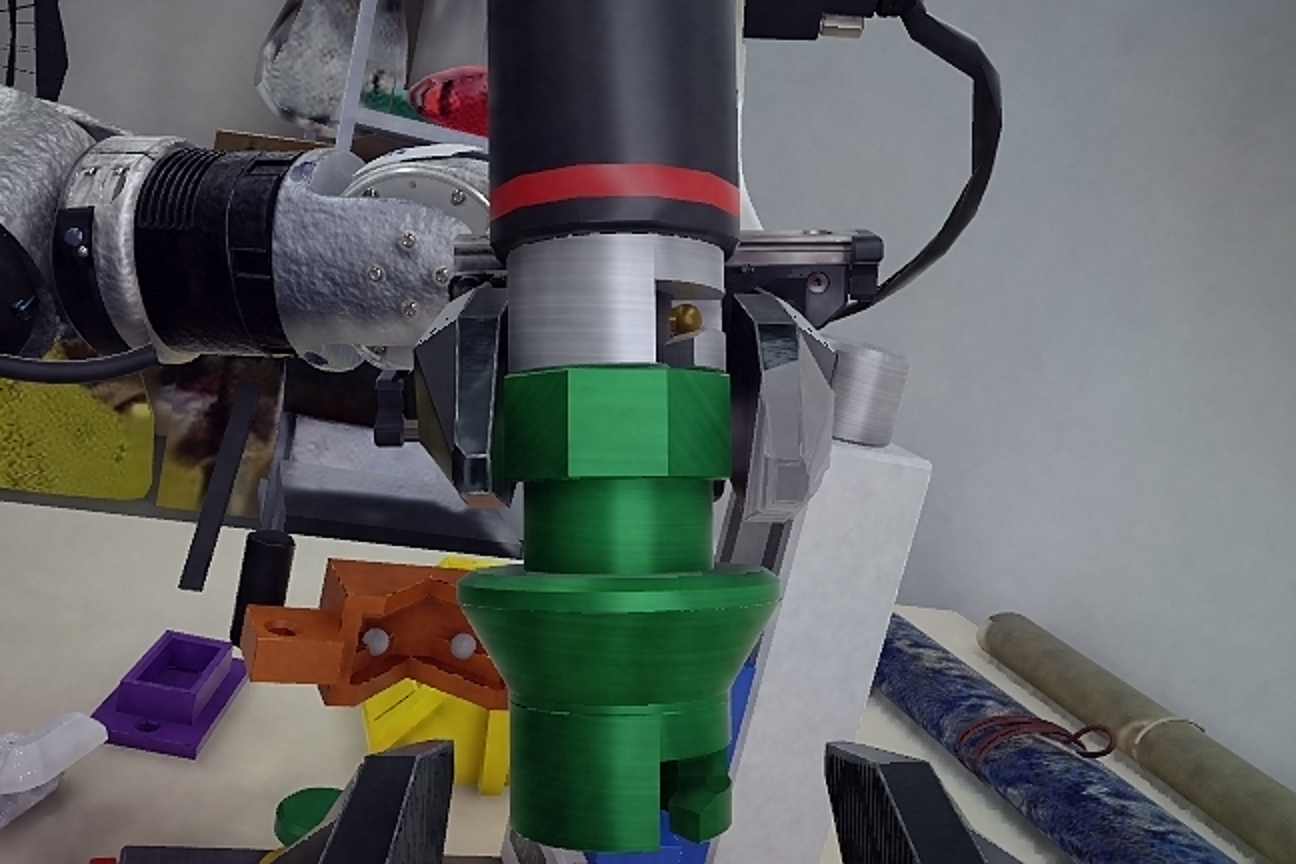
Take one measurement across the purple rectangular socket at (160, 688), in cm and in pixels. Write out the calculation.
Physical size ≈ 4.9 cm
Edges: (130, 668), (217, 725)
Apparent size = √((217 − 130)² + (725 − 668)²) = 104 px
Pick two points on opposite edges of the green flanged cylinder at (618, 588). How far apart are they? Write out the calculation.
Physical size ≈ 6.2 cm
Edges: (565, 368), (677, 833)
Apparent size = √((677 − 565)² + (833 − 368)²) = 478 px
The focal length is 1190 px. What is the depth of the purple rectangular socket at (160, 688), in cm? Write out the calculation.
Distance = focal length × physical size / apparent size = 1190 × 4.9 / 104 = 56.1 cm
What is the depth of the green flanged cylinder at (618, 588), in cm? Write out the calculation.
Distance = focal length × physical size / apparent size = 1190 × 6.2 / 478 = 15.4 cm
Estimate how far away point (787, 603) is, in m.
0.321
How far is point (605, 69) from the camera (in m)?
0.150
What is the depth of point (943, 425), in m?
1.174
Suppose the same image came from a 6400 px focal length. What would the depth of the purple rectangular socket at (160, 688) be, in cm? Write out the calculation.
Distance = focal length × physical size / apparent size = 6400 × 4.9 / 104 = 301.5 cm
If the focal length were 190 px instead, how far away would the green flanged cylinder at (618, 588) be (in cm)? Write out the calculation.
Distance = focal length × physical size / apparent size = 190 × 6.2 / 478 = 2.5 cm
